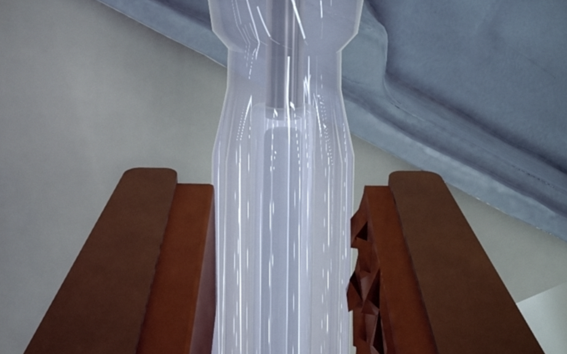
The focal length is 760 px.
**I want to know how far the point at <529, 276> is from the camera.**
13.4 centimetres

**What's the distance to the point at <501, 258> from the camera position?**
13.3 centimetres

**Say the depth of the point at <394, 81>.**
11.4 centimetres

**The point at <139, 17> vs the point at <564, 19>: is the first one nearer the camera? Return a boolean.**
true

**Next, the distance between the point at <564, 19> and the point at <394, 81>.**
2.7 centimetres

**How far away does the point at <72, 84> sit from the point where this was shot?**
12.1 centimetres

**Between the point at <501, 258> and the point at <22, 337>, what's the distance?**
8.6 centimetres

